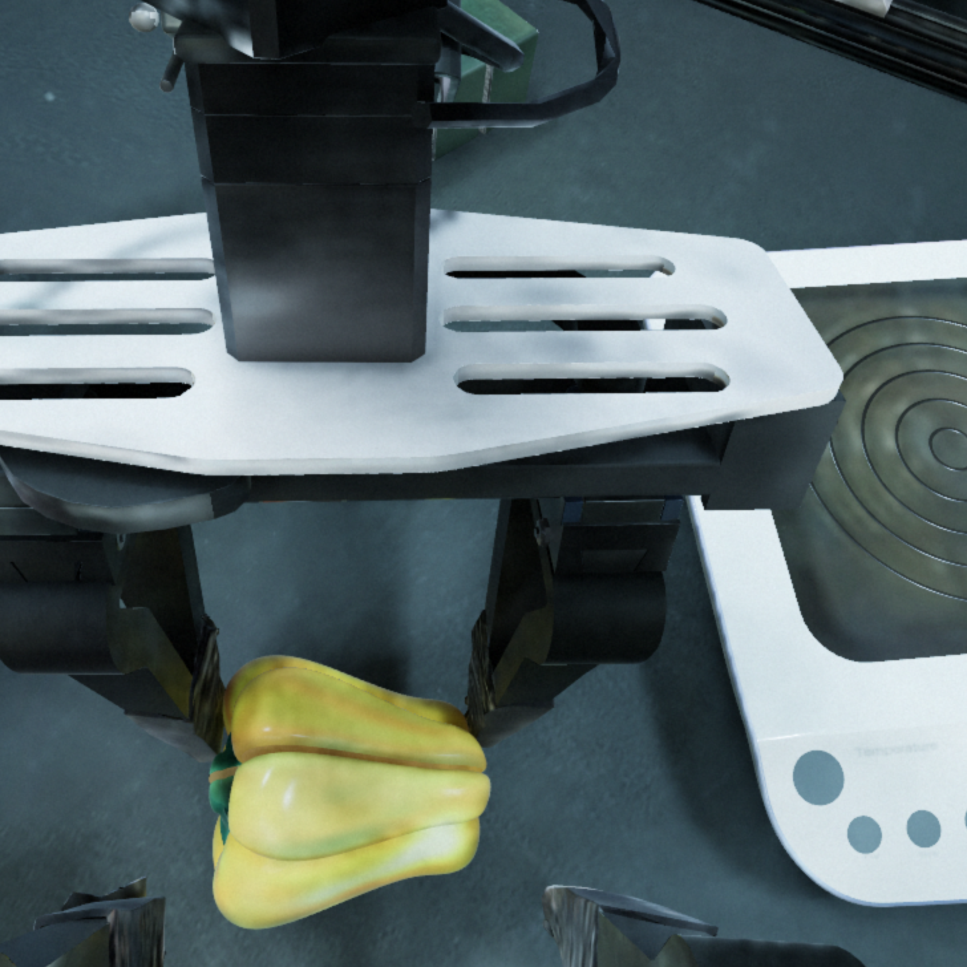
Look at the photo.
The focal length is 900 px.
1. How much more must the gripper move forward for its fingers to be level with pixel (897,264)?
9.6 centimeters
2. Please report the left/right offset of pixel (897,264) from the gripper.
right by 16.6 centimeters
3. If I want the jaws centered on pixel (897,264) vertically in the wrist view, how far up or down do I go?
up by 15.5 centimeters
